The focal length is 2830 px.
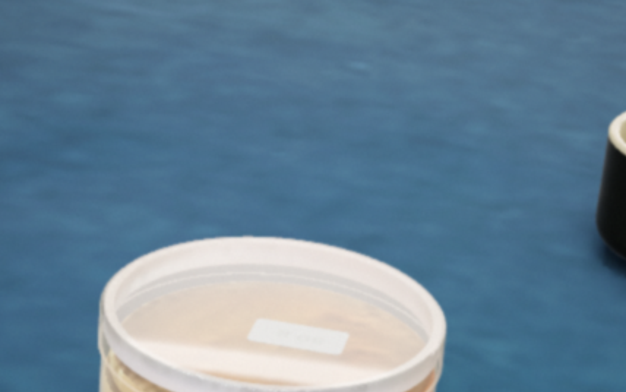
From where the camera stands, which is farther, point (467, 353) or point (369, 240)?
point (369, 240)

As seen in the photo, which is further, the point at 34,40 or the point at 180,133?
the point at 34,40

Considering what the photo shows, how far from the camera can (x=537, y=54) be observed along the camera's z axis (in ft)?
3.426

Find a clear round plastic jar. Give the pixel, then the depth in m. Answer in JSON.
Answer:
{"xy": [252, 338], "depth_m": 0.705}

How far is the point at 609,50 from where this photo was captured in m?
1.055

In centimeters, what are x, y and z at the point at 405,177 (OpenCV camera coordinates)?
(3.0, -0.6, 93.0)

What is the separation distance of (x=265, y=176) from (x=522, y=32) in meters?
0.180

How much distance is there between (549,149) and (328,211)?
0.099m

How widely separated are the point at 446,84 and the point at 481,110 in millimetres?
25

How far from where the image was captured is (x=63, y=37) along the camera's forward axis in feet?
3.350

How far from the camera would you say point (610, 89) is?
1.018 meters

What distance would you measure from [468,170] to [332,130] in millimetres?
52

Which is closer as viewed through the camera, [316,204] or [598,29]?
[316,204]

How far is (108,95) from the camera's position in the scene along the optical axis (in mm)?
974

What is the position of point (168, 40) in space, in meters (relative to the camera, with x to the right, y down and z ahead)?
(-0.052, -0.056, 1.027)

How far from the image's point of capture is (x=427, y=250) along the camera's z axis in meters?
0.879

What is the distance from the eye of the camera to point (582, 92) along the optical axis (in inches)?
39.88

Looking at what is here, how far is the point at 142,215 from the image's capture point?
0.886 m
